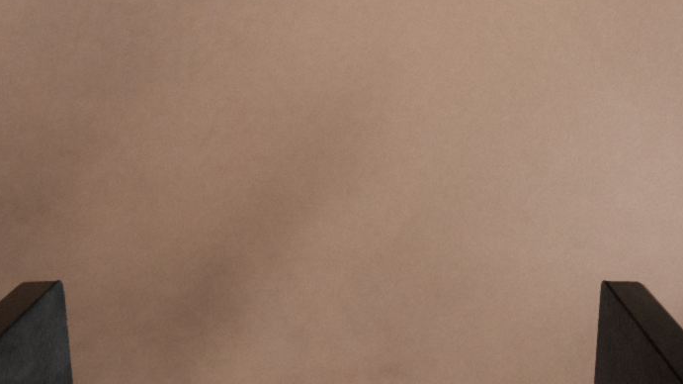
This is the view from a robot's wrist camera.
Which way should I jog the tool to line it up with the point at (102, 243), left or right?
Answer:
Compared with the jaws, the point at (102, 243) is off to the left.
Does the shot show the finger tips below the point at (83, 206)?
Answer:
Yes.
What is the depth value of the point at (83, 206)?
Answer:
The camera sees the point at (83, 206) at a depth of 30 centimetres.
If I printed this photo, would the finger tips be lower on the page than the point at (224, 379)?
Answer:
No.
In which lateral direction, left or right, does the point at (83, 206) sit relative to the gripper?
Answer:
Aligning the TCP with the point at (83, 206) requires a shift to the left.
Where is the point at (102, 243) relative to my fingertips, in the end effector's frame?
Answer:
The hand-frame displacement from the fingertips to the point at (102, 243) is 10 centimetres left, 4 centimetres down and 16 centimetres forward.
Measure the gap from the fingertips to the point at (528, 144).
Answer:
Measured at the fingertips, my distance to the point at (528, 144) is 24 centimetres.
